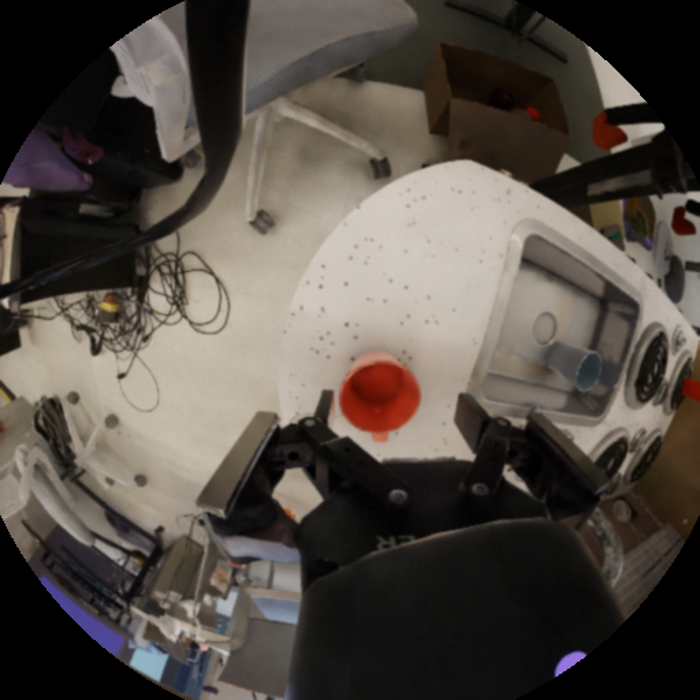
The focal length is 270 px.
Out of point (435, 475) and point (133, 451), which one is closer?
point (435, 475)

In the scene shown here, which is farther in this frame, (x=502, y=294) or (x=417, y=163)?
(x=417, y=163)

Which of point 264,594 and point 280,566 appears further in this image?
point 280,566

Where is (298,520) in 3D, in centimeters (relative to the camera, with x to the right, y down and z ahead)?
(-23.8, 78.9, 104.7)

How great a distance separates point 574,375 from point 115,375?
4.697 feet

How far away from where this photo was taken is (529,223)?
175 mm

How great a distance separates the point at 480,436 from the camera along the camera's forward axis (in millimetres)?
121

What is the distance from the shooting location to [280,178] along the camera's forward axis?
0.648 meters

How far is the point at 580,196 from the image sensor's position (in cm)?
33.6

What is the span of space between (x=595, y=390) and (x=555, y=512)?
0.329 metres

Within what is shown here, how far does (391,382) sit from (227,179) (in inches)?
31.83

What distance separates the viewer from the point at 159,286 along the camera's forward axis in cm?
74.2

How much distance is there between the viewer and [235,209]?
674 mm

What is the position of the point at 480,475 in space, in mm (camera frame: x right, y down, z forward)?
(41, 40, 71)

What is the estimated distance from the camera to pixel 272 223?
650 millimetres

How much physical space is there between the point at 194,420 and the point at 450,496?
1066mm

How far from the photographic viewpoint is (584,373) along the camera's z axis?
0.789 ft

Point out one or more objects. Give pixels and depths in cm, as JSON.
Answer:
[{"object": "chair", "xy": [302, 59], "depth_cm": 17.9}, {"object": "grey cup", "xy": [588, 372], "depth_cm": 23.5}, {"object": "red cup", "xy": [393, 390], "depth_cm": 21.8}]
